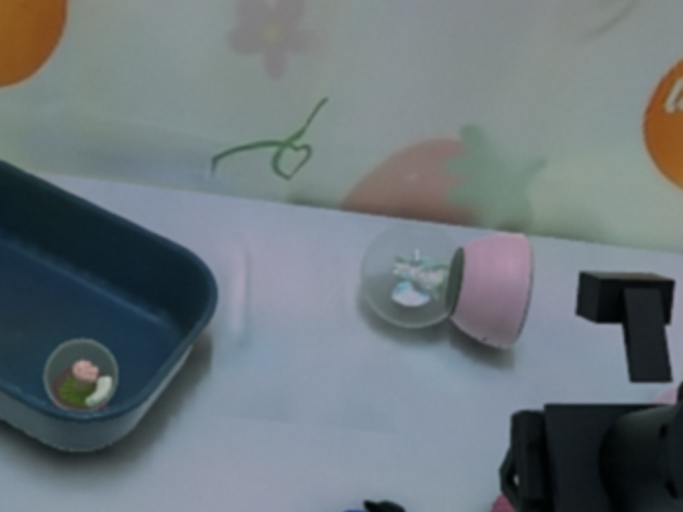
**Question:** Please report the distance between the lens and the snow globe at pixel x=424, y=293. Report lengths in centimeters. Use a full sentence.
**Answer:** The estimated depth of the snow globe at pixel x=424, y=293 from the camera is 67.8 cm.

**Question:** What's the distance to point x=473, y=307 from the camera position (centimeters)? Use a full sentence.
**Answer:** Point x=473, y=307 has a depth from the camera of 68.7 cm.

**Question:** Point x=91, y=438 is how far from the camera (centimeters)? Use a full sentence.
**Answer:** Point x=91, y=438 is at a depth of 57.1 cm.

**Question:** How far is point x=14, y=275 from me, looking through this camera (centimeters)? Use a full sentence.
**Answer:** By my estimate, point x=14, y=275 is 67.8 cm from the camera.

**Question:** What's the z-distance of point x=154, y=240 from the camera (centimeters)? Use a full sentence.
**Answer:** In camera coordinates, point x=154, y=240 has a depth of 65.4 cm.

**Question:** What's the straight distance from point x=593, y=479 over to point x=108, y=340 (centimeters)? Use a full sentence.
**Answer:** Point x=593, y=479 and point x=108, y=340 sit about 33.2 cm from each other.

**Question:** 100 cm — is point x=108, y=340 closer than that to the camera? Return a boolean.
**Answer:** True

